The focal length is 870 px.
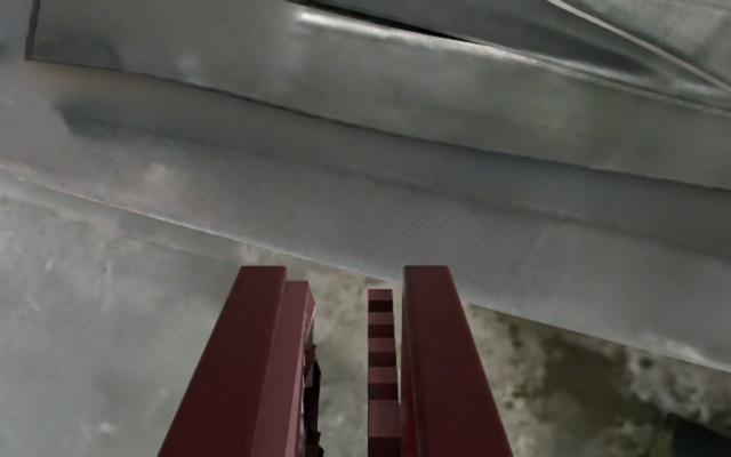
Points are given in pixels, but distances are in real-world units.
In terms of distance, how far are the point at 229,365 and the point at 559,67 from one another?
0.37 metres

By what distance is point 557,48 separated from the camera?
40.4 centimetres

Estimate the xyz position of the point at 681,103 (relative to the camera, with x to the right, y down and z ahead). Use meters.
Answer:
(0.147, -0.058, 0.406)

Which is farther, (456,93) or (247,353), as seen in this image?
(456,93)

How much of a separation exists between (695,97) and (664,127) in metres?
0.02

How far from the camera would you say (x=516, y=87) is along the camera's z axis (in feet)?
1.34

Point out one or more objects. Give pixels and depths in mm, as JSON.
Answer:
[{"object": "long grey strip", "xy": [327, 62], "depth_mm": 412}]

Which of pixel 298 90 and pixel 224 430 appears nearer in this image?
pixel 224 430

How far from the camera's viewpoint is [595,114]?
40.7 centimetres

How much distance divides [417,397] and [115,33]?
394mm

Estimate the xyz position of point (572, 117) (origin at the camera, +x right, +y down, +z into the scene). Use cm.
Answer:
(9.7, -5.2, 40.7)

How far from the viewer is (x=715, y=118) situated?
405 millimetres

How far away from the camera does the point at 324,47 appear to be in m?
0.41

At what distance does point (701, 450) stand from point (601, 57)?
72.3cm

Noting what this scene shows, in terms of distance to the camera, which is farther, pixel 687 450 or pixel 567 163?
pixel 687 450

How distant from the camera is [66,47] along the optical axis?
41.6 cm

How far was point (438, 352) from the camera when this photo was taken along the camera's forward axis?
0.199ft

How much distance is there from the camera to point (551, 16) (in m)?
0.41
